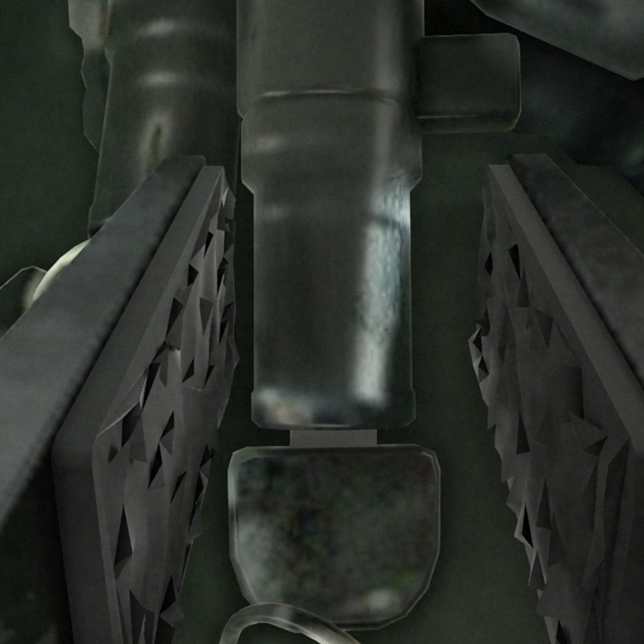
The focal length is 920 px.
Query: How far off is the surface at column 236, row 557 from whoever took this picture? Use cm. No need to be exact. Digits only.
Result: 10
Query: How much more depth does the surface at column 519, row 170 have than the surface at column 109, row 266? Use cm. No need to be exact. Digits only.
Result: 2
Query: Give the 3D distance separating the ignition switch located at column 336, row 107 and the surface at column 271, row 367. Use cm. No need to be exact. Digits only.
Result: 3
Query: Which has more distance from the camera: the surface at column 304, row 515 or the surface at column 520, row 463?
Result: surface at column 304, row 515
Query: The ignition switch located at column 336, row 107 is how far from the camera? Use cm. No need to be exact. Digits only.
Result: 9
